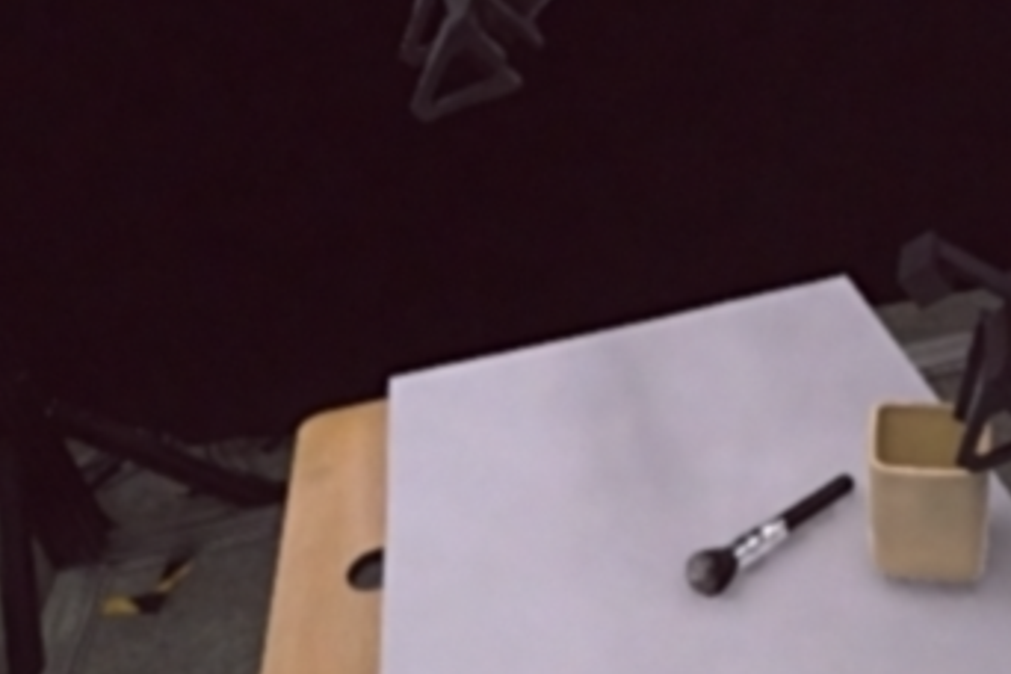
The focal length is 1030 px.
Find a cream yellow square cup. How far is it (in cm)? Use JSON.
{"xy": [903, 447], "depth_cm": 77.8}
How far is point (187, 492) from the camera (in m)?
1.938
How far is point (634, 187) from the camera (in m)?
1.901
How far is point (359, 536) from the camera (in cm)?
90.6
